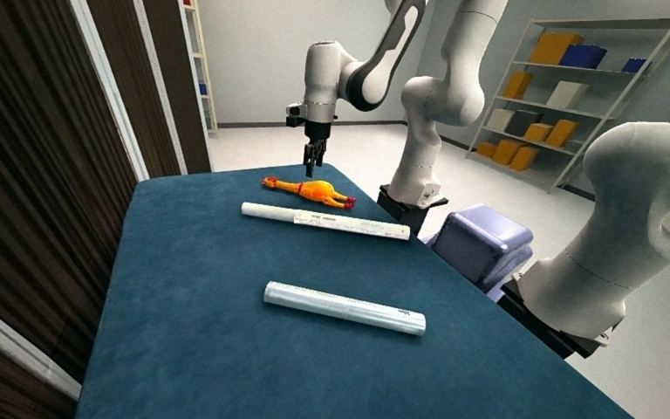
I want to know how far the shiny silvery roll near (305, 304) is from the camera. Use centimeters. 42.3 cm.
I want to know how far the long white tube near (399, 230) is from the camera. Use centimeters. 63.9 cm.
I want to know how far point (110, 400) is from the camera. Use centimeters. 30.4 cm.
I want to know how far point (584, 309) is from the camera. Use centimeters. 43.4 cm.
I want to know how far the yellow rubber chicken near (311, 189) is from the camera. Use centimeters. 74.2 cm.
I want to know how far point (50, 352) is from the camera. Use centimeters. 49.1 cm.
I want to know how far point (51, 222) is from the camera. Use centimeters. 49.1 cm.
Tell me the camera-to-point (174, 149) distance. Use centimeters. 121.3 cm.
